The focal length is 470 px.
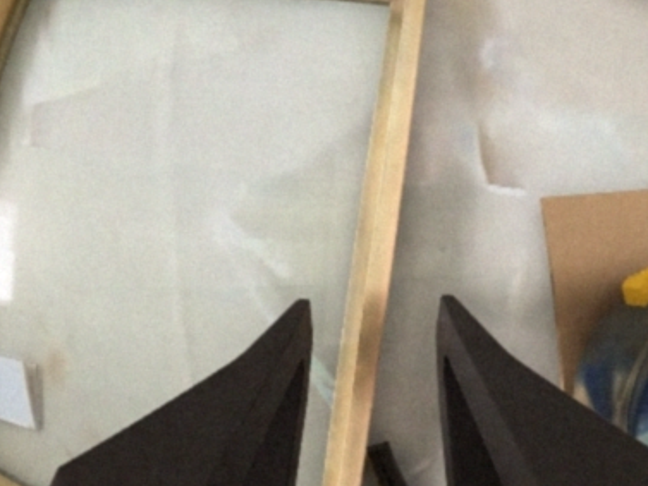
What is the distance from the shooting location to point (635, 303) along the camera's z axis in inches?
4.47

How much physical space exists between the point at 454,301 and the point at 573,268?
58mm

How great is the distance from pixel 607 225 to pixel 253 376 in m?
0.120

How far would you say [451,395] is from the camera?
0.097m

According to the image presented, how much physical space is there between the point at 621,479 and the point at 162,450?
0.179ft

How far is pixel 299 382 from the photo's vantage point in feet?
0.345

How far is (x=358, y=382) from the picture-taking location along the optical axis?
123mm

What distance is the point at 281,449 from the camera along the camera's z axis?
0.096 m

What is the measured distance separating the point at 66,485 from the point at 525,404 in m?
0.060

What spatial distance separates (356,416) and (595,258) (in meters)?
0.089

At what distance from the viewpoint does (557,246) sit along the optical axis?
0.134 meters

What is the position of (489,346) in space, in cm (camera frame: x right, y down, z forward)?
(2.9, 1.9, 7.9)

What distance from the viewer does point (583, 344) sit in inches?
5.18

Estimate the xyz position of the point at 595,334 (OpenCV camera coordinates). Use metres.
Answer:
(0.081, 0.031, 0.124)

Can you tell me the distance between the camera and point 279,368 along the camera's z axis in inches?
3.25

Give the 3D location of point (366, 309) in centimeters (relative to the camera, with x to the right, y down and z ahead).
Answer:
(1.1, 1.8, 12.4)

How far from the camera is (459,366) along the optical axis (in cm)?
8.4

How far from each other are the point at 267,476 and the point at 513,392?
0.189 feet
